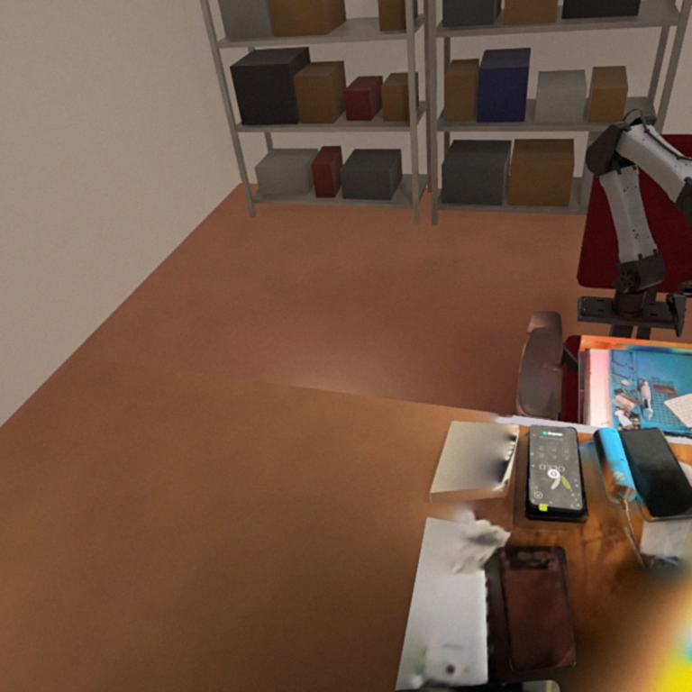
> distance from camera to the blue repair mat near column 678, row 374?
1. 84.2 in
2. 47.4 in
2
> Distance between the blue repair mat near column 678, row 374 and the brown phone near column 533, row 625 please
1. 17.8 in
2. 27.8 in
2
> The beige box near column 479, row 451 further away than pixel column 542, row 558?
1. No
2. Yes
2
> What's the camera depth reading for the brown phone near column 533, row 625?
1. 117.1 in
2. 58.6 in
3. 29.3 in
3
